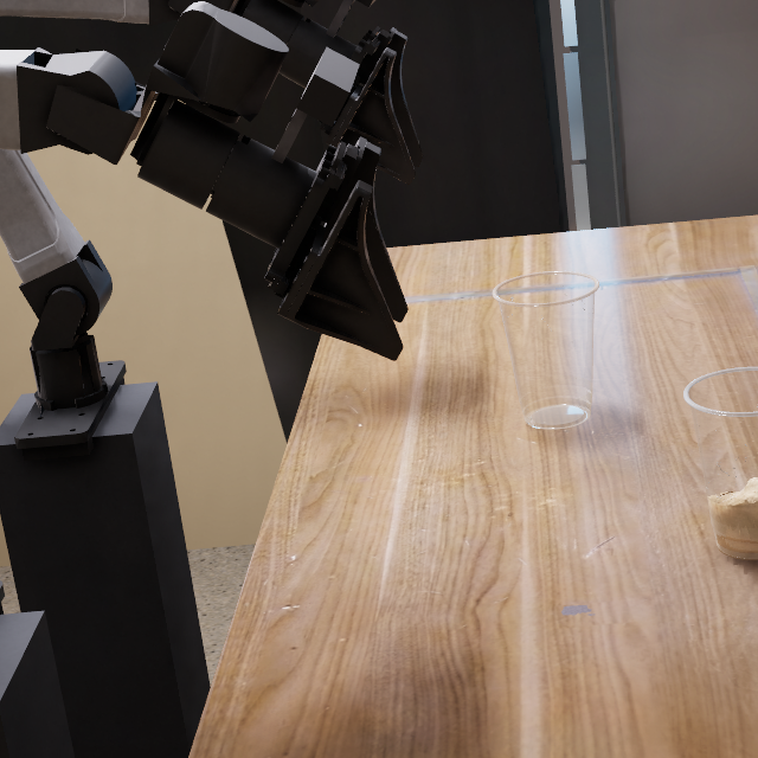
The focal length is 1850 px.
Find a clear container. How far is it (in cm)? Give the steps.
Location: (552, 297)
Edge pixels: (539, 428), (547, 271)
Span in pixels = √((547 − 539)² + (428 − 271)²) = 157 px
True span ≈ 14.4 cm
Depth = focal length × true span ÷ span in pixels = 1850 × 14.4 ÷ 157 = 169.7 cm
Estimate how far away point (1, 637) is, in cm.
137.3
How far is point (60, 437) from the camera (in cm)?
171.6
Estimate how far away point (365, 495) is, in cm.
154.8
